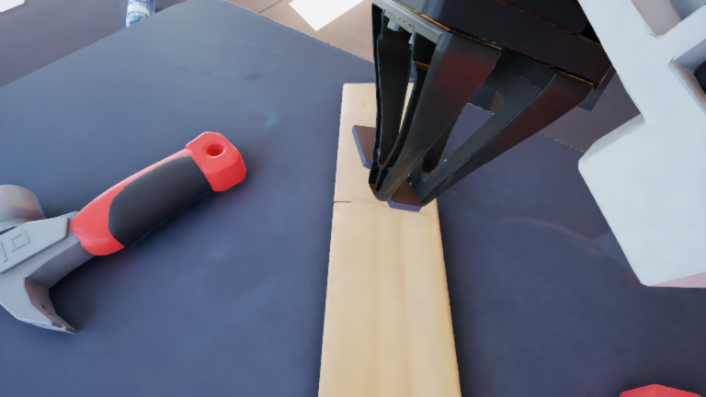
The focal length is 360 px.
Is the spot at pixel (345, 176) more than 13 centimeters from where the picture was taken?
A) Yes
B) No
A) Yes
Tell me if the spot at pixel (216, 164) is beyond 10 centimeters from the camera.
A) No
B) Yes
B) Yes
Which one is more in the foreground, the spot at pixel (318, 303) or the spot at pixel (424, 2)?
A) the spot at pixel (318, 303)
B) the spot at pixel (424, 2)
B) the spot at pixel (424, 2)
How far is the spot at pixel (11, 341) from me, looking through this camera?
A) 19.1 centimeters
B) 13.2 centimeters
A) 19.1 centimeters
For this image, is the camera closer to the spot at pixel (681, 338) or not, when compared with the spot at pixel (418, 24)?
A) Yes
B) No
B) No
